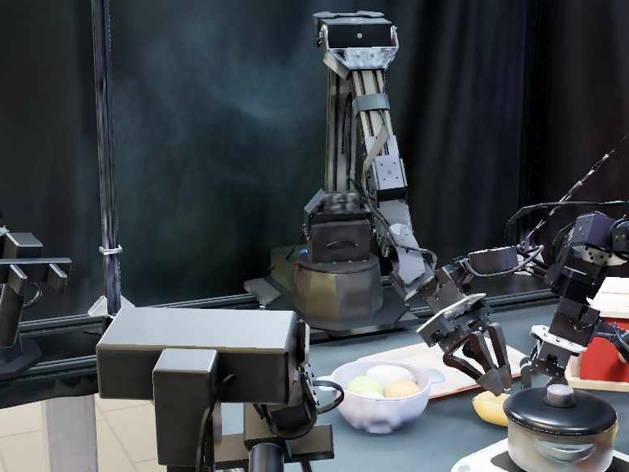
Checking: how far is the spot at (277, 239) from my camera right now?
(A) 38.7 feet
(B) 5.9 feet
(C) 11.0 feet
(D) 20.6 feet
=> (B)
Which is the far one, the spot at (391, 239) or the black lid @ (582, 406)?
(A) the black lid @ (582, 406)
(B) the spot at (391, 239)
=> (B)
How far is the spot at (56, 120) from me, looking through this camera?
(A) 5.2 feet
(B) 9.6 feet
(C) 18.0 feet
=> (A)
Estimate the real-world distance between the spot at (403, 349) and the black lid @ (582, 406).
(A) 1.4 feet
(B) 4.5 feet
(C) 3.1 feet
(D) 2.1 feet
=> (A)
